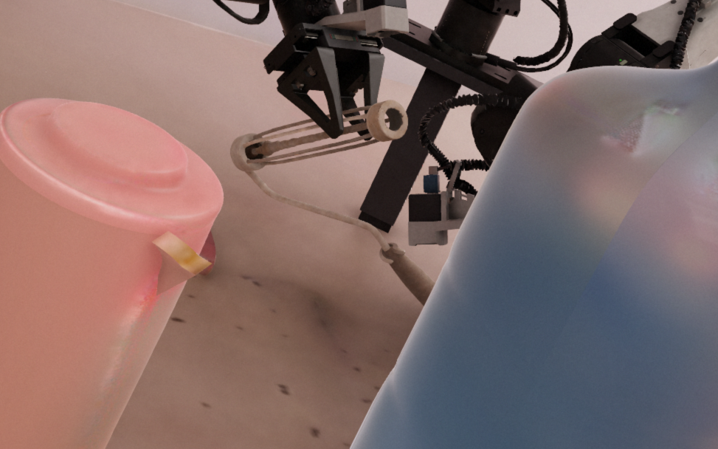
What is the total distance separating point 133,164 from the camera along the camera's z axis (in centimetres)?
90.0

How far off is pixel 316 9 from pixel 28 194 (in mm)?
549

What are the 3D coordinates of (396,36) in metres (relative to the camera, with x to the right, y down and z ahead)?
(0.040, -0.202, 1.606)

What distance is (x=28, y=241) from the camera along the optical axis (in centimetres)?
88.8

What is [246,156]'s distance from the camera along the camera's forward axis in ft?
4.897

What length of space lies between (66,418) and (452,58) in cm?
77.6

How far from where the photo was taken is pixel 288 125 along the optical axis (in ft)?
4.782

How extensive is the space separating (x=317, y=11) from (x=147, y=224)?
1.758 feet

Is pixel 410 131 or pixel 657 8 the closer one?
pixel 657 8

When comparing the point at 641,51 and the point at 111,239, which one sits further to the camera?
the point at 641,51

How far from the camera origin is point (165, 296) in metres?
0.935

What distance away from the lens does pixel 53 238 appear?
34.75 inches

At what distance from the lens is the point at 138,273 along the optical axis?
903 millimetres

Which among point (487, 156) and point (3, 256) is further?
point (487, 156)

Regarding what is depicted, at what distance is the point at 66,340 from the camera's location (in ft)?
2.994

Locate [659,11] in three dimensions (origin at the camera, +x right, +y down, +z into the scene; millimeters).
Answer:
(256, -182, 1276)

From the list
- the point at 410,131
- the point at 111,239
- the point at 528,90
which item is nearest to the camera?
the point at 111,239

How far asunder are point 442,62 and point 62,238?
2.594 feet

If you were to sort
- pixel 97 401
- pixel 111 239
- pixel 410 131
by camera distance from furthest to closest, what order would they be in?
pixel 410 131 > pixel 97 401 > pixel 111 239

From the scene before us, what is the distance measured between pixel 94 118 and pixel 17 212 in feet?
0.281

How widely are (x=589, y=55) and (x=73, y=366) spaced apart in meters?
0.553

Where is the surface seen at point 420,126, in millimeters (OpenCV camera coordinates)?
(53, -83, 1270)

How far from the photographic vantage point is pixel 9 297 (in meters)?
0.904
